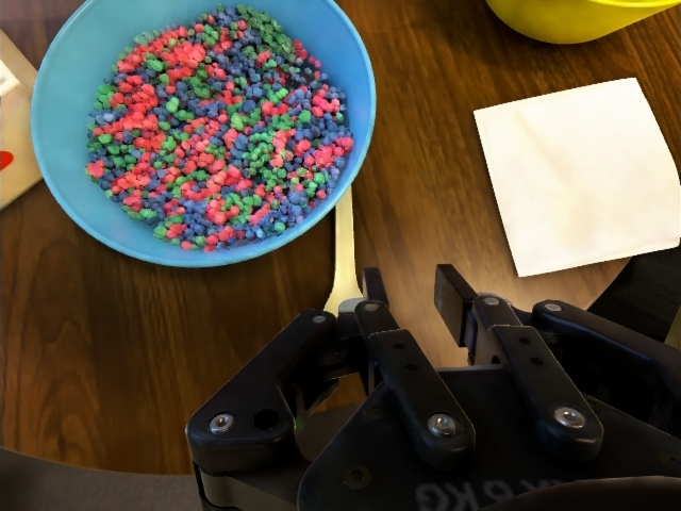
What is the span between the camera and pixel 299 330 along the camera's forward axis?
0.371 feet

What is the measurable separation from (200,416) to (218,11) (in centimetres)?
23.4

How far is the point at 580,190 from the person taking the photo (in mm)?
247

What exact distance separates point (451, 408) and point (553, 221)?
213 mm

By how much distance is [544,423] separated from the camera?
2.80 inches

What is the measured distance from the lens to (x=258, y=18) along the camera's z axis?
220 mm

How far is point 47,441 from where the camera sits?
219mm

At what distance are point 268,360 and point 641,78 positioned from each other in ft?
1.088

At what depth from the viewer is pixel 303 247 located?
241 millimetres

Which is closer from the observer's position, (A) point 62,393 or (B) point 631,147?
(A) point 62,393

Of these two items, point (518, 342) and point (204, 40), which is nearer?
point (518, 342)

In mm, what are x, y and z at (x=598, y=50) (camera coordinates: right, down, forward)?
(191, -152, 269)

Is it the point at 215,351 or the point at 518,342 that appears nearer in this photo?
the point at 518,342

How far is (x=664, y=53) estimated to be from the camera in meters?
0.269

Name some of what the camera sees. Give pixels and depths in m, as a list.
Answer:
- white paper towel (546, 166): 0.250 m
- blue bowl (59, 110): 0.193 m

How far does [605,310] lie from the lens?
4.219ft

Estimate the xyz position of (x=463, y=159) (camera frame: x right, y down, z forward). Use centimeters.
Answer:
(8.6, -6.7, 25.3)

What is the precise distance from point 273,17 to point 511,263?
0.706 feet
